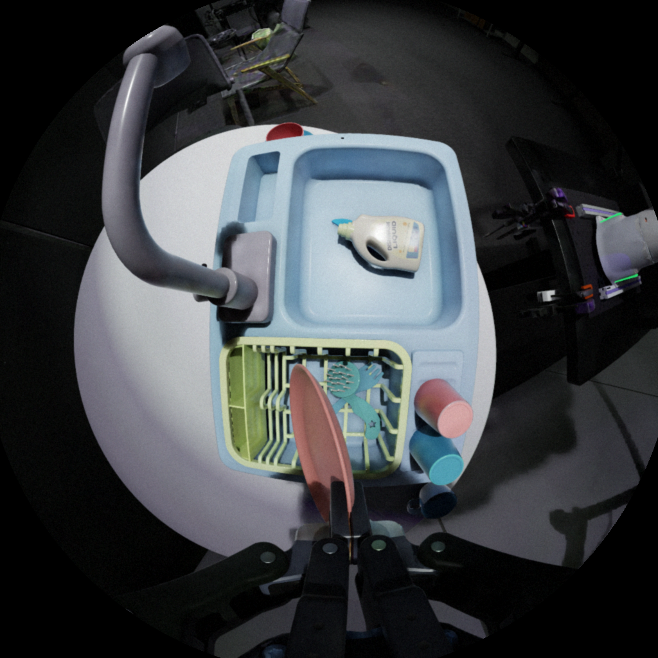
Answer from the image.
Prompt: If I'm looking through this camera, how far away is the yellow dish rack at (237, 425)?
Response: 23.1 centimeters or so.

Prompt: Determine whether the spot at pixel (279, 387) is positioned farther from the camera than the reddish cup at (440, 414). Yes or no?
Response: yes

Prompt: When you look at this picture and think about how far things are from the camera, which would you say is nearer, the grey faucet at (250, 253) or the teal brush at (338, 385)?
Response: Going with the grey faucet.

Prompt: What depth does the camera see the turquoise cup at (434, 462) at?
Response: Estimated at 15.1 centimeters.

